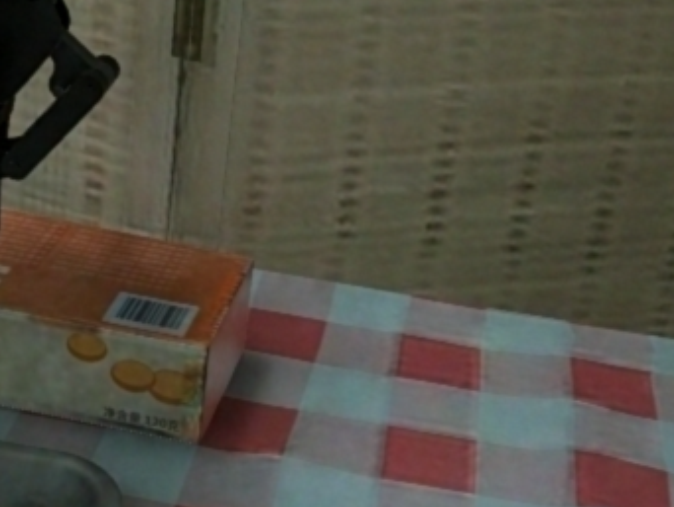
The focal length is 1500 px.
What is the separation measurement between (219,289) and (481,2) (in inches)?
12.77

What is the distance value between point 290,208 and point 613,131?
8.52 inches

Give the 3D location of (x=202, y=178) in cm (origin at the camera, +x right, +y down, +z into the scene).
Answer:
(-8.1, -4.5, 89.6)

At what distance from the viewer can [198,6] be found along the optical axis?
32.78 inches

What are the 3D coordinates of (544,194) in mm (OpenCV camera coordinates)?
(133, -38, 990)

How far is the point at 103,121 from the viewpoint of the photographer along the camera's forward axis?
892 millimetres

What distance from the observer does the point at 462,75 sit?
3.046ft

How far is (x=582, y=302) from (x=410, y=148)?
0.19 metres

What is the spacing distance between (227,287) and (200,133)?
0.764ft

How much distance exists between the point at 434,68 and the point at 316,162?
3.56 inches

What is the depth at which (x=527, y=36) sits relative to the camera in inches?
36.65

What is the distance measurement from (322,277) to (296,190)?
68 millimetres

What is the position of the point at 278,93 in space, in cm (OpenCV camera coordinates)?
(-3.5, -9.4, 89.1)

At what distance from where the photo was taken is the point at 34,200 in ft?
3.05

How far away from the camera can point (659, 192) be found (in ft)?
3.34

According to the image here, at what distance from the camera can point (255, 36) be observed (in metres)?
0.87

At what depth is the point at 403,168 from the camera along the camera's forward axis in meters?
0.95

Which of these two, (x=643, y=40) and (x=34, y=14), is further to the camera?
(x=643, y=40)

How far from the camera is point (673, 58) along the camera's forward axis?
3.185 feet
